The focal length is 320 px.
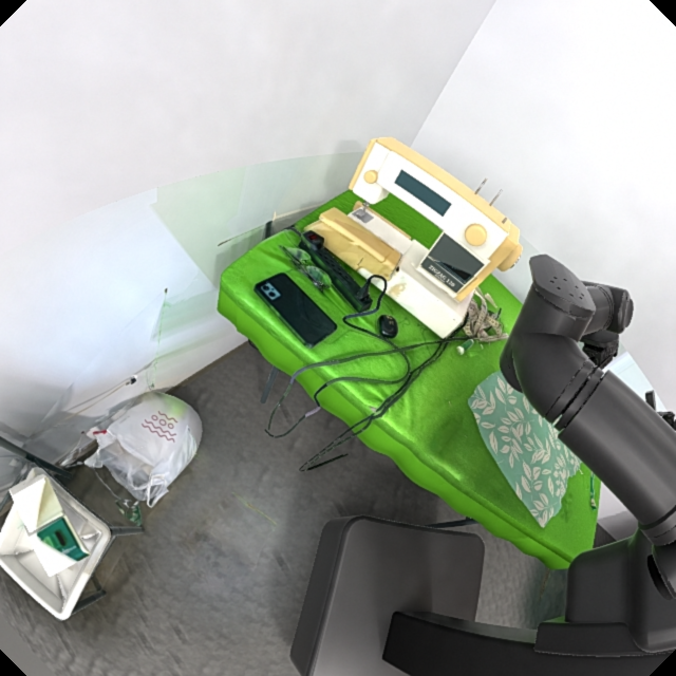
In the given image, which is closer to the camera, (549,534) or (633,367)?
(549,534)

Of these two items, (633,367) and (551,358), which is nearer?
(551,358)

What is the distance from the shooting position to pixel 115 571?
690 millimetres

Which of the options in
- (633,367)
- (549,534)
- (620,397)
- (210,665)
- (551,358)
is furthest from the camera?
(633,367)

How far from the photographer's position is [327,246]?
2.462ft

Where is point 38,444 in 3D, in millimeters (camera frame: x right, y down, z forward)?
(-914, 324, 619)

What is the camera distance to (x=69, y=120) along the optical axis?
0.25 meters

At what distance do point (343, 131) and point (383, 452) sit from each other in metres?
0.81

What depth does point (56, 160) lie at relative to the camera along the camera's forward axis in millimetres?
275

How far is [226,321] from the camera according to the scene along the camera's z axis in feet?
3.56

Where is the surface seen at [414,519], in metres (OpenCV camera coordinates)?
(0.334, 0.791, 1.201)

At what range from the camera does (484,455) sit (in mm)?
592

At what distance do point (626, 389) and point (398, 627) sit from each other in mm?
896

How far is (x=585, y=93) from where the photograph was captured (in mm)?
563

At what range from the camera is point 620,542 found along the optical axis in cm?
28.1

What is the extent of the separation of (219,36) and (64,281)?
0.51 metres

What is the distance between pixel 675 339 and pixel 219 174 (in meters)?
1.67
